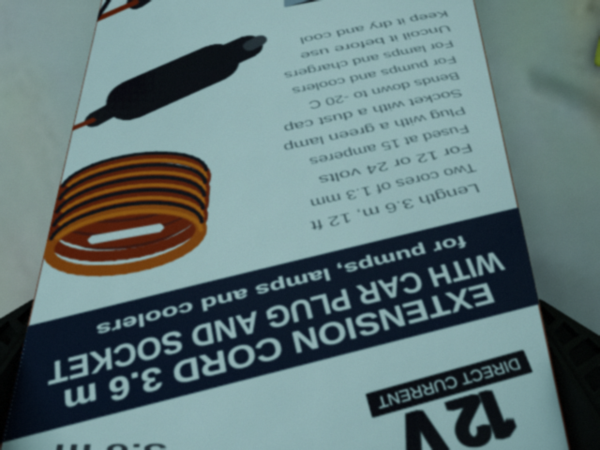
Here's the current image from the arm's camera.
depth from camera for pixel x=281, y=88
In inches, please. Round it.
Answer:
4 in
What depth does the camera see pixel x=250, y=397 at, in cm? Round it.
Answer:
8 cm
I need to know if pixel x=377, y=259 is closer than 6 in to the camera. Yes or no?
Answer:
yes
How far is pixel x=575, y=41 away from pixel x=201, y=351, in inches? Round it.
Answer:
8 in
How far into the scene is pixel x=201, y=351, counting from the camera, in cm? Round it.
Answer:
8 cm
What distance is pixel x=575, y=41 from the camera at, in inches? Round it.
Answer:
7 in
